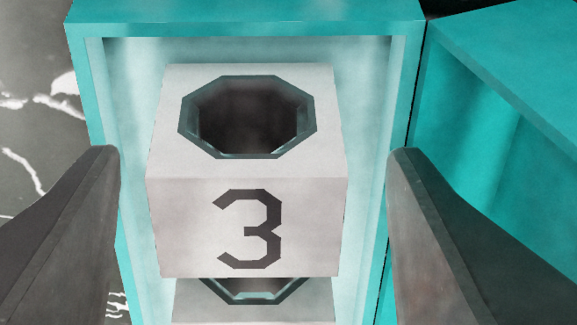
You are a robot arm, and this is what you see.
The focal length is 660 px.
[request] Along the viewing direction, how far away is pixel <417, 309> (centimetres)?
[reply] 14.1 centimetres
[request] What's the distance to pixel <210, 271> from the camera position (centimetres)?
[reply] 17.0 centimetres
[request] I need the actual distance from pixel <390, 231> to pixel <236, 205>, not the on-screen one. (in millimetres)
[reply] 39 millimetres
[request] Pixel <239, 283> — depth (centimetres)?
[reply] 23.1 centimetres
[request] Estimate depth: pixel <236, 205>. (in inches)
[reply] 6.1 inches
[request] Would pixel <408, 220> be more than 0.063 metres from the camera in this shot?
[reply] yes
